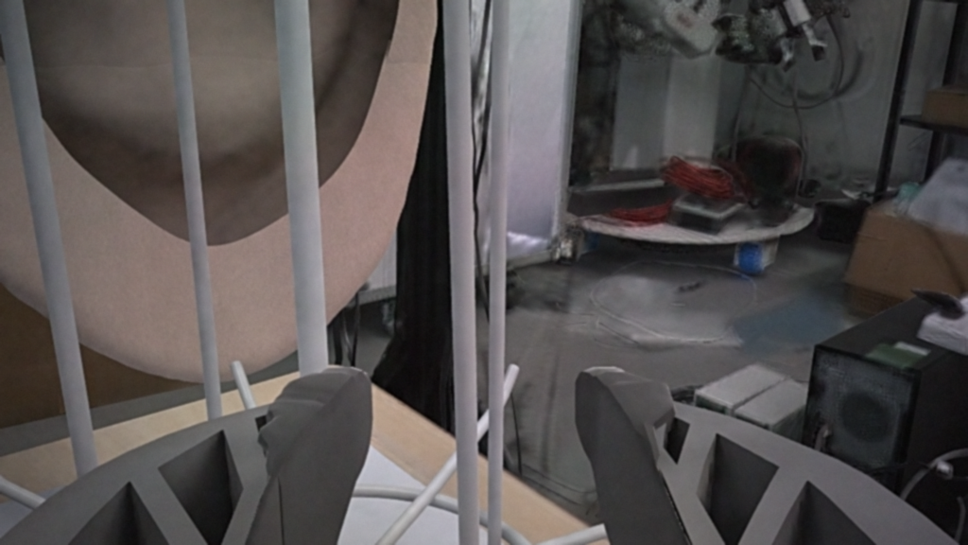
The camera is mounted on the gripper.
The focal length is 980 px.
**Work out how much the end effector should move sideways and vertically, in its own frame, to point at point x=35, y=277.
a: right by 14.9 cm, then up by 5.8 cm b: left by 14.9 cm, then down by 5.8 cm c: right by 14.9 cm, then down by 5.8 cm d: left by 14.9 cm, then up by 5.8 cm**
b

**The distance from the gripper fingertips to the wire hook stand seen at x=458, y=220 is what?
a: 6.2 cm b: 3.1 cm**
b

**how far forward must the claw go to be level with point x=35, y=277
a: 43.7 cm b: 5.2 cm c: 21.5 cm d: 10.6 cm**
c

